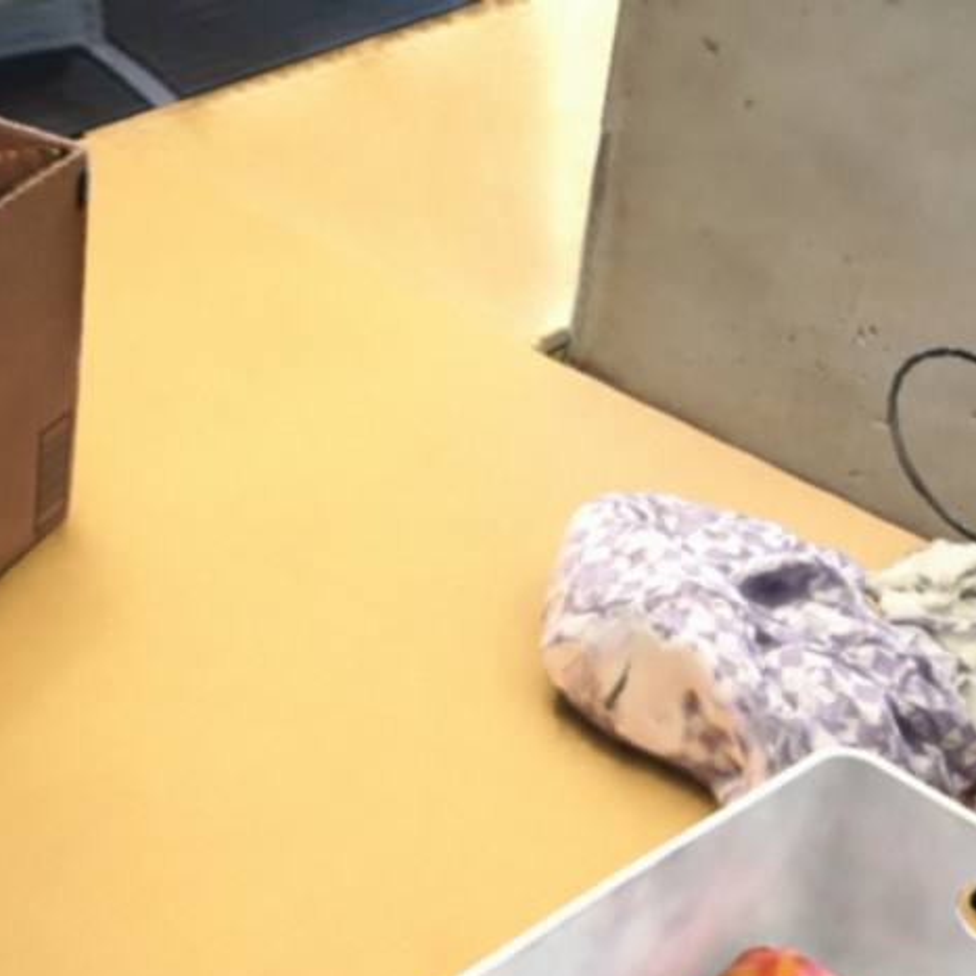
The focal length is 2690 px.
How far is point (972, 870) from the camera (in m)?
1.409
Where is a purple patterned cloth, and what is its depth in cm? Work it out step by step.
Pixel: (667, 588)
Opposite edges: (543, 610), (975, 725)
Span in pixels = √((975 − 543)² + (725 − 610)²) = 447 px
True span ≈ 27.5 cm
Distance from the camera = focal length × true span ÷ span in pixels = 2690 × 27.5 ÷ 447 = 165.5 cm
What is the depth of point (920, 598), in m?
1.745
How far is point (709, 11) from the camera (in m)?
1.875
